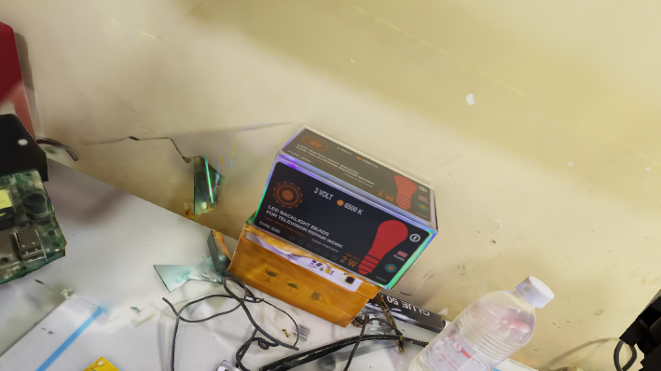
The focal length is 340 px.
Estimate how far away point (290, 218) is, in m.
0.380
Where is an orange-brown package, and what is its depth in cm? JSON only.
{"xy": [332, 271], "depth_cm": 40.6}
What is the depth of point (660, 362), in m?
0.111
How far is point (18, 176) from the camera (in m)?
0.313
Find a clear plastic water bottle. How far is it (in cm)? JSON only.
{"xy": [512, 321], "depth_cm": 34.5}
